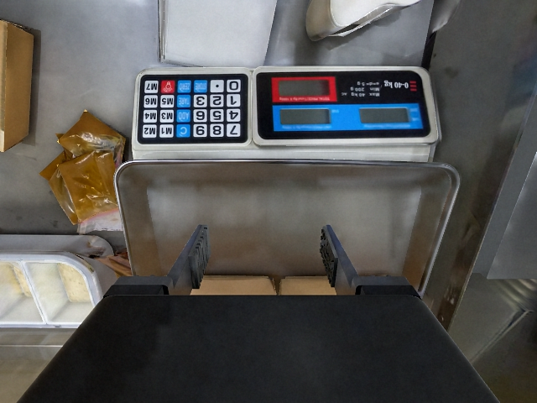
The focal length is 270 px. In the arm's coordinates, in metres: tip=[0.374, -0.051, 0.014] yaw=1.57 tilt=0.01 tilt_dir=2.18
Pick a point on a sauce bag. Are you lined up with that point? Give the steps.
Sauce bag: pixel (80, 138)
Spot straight below the gripper: (264, 190)
Offset right in the picture ≈ -0.237 m
Offset up in the picture ≈ 0.039 m
Picture right, in the arm's axes = (cos(yaw), sin(yaw)) = (cos(1.57), sin(1.57)) = (0.001, 1.000)
Picture up, in the arm's axes = (-sin(yaw), cos(yaw)) = (-1.000, 0.001)
Move = offset right × picture right + offset up × picture up = -0.237 × (0.001, 1.000) + 0.039 × (-1.000, 0.001) = (-0.039, -0.237) m
Goal = tip + move = (0.374, -0.051) + (-0.039, -0.237) = (0.335, -0.288) m
Distance to move = √((-0.039)² + (-0.237)²) = 0.240 m
Lined up (within 0.02 m)? 0.240 ≥ 0.02, so no
